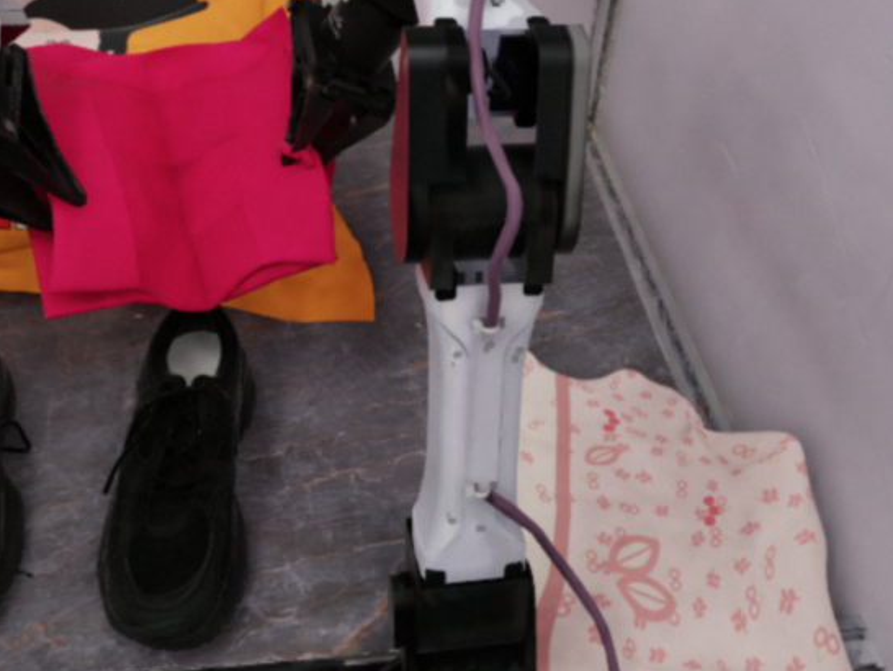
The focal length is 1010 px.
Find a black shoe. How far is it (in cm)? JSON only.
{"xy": [177, 552], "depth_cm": 69.7}
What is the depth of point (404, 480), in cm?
83.4
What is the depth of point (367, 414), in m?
0.885
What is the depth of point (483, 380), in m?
0.542
